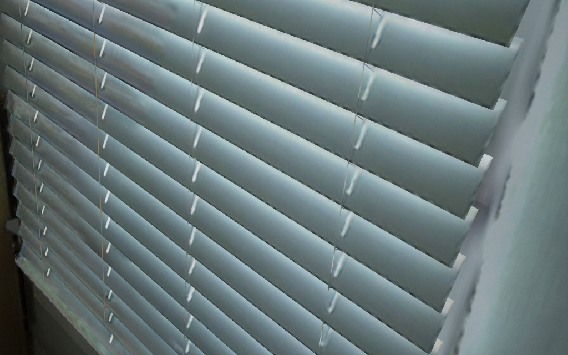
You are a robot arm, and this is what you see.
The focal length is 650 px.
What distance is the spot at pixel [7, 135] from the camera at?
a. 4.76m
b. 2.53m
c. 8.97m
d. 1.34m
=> d.
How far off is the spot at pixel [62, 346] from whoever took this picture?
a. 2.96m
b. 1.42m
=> b.
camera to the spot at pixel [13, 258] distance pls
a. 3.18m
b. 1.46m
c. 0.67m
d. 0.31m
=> b.
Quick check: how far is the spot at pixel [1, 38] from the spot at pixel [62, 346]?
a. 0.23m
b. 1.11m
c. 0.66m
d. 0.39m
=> c.
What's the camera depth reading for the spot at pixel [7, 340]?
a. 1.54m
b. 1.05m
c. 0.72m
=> a.
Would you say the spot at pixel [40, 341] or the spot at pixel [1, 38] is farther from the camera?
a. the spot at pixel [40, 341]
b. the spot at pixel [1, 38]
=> a.
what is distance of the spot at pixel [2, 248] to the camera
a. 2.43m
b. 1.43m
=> b.
